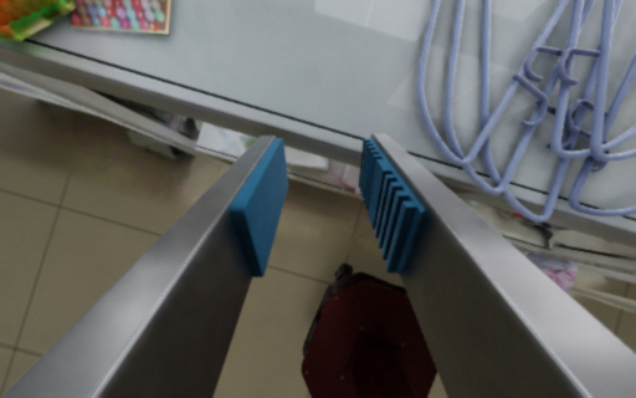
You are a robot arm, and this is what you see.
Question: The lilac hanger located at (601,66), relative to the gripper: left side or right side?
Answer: right

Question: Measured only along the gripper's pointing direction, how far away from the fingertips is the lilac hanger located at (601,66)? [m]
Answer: about 0.089 meters

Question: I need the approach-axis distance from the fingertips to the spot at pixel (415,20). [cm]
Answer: about 12.9 centimeters

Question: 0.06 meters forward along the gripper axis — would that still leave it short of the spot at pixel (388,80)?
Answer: yes

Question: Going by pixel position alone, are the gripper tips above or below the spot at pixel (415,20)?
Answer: below

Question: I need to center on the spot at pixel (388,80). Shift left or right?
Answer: right

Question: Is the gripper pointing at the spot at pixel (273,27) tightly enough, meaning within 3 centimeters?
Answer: no

